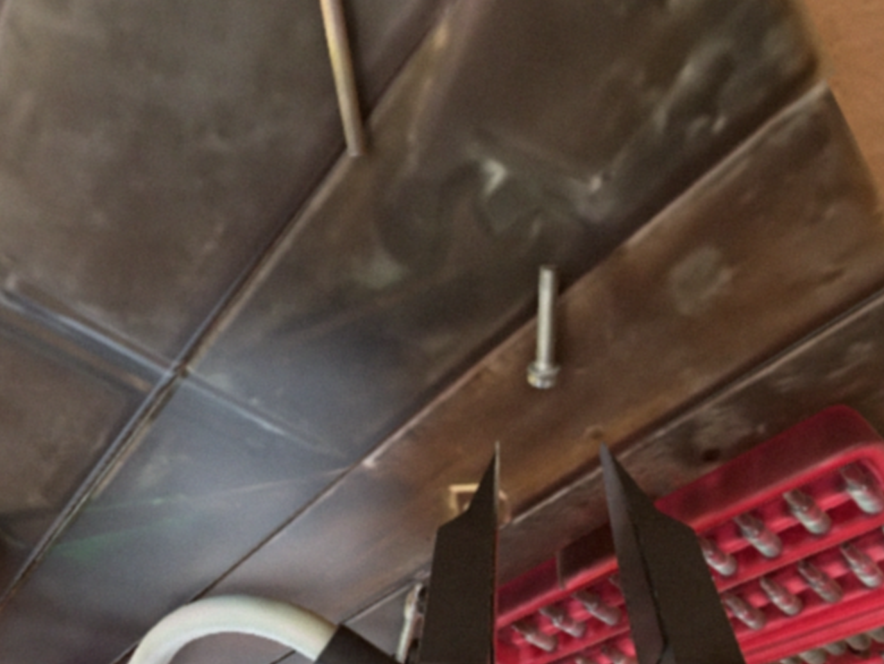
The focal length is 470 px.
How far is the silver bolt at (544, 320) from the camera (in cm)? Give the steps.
Actual size ≈ 4.4 cm
Edges: (544, 264), (544, 388)
Size in the image = 388 − 264 = 124 px
Distance from the camera = focal length × actual size / size in the image = 470 × 4.4 / 124 = 16.7 cm
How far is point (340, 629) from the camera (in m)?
0.269
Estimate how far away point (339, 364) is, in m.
0.182
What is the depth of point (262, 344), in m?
0.177
